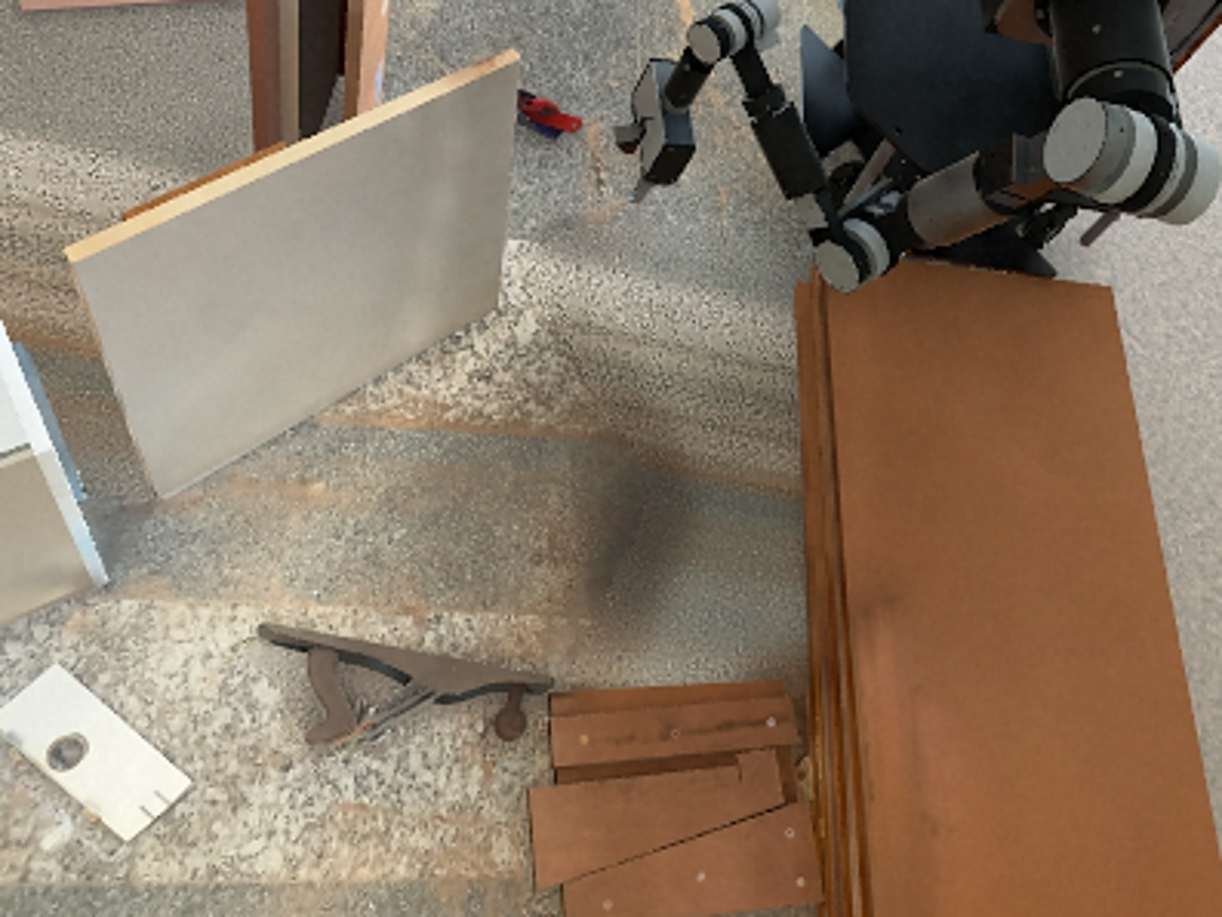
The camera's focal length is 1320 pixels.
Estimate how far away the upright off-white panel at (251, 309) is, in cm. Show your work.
Physical span ~ 50.5 cm
Edges: (107, 374), (507, 194)
Span in the image = sqrt((507 - 107)**2 + (374 - 194)**2) = 439 px
Distance from the camera = focal length * physical span / span in the image = 1320 * 50.5 / 439 = 151.8 cm
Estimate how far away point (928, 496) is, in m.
1.761
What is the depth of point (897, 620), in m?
1.664
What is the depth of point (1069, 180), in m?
1.383
